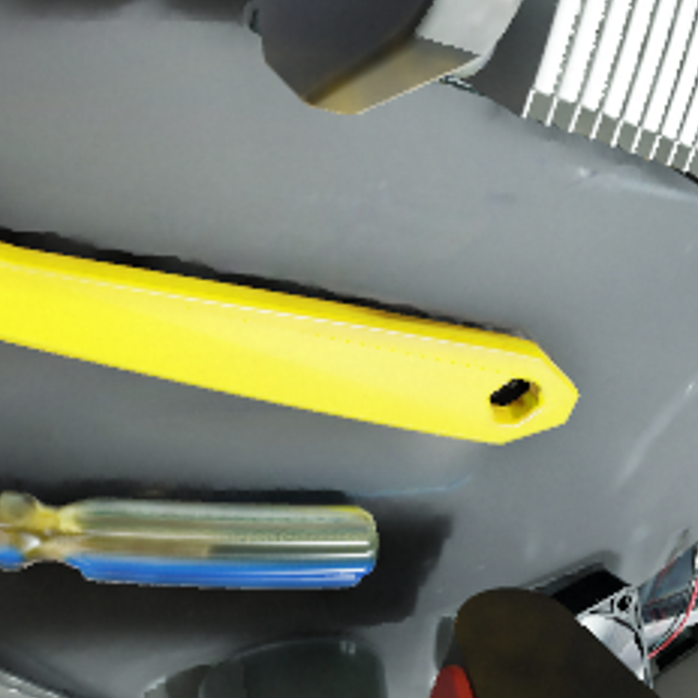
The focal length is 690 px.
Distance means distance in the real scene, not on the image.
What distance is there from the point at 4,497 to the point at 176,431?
36 mm

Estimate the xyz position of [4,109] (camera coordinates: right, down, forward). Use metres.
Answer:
(-0.049, -0.035, 0.086)

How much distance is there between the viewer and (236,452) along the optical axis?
131mm

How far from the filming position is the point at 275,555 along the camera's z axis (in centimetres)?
12.7

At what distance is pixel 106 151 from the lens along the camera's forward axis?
9.3cm

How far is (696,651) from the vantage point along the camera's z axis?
228 mm

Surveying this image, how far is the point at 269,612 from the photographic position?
0.165m

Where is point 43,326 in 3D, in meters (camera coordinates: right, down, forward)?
(-0.044, -0.003, 0.091)

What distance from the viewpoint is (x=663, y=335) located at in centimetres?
14.0

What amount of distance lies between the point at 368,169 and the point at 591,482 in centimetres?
10.1

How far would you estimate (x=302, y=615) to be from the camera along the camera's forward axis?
16.8 cm

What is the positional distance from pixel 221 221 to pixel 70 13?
0.039 meters

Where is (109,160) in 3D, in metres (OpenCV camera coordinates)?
(-0.035, -0.028, 0.094)

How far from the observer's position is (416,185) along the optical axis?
10.8 cm

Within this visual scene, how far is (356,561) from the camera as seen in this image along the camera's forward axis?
131mm
